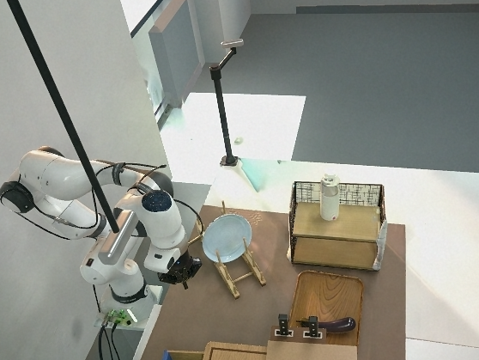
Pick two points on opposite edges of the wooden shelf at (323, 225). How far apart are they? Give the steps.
True span ≈ 33.0 cm
Edge pixels: (288, 224), (387, 228)
Span in pixels = √((387 - 288)² + (228 - 224)²) = 99 px
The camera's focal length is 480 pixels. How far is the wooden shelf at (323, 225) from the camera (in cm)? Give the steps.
Depth = focal length · true span / span in pixels = 480 · 33.0 / 99 = 160.0 cm
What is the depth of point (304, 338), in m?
1.23
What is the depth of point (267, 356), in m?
1.21
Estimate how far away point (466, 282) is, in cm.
157.9
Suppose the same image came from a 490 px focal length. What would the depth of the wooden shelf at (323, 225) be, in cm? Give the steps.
Depth = focal length · true span / span in pixels = 490 · 33.0 / 99 = 163.3 cm
